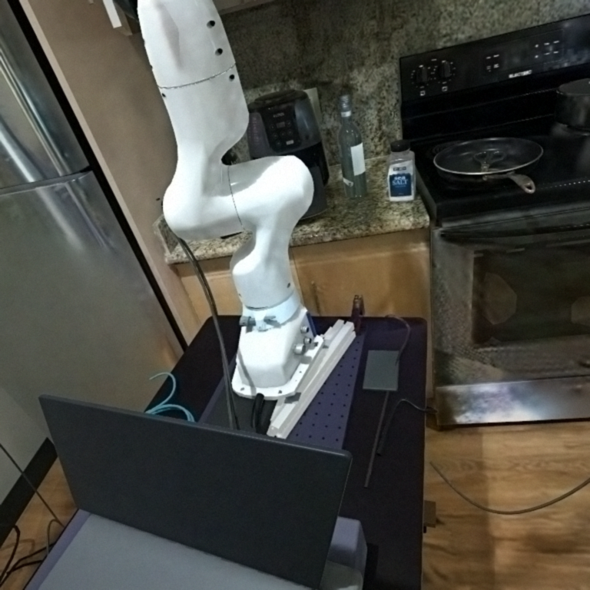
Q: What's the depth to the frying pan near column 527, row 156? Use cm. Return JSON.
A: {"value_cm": 110.9}
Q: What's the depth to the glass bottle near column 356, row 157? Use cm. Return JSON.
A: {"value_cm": 123.1}
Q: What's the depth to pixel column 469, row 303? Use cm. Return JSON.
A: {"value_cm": 118.9}
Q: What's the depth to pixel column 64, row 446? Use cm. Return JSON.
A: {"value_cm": 50.2}
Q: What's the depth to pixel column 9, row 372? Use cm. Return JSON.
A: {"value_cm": 141.0}
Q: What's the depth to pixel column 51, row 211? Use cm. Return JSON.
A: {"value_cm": 101.1}
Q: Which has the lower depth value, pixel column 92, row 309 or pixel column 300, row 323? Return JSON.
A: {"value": "pixel column 300, row 323"}
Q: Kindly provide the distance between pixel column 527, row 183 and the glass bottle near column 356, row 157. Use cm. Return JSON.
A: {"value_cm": 53.8}
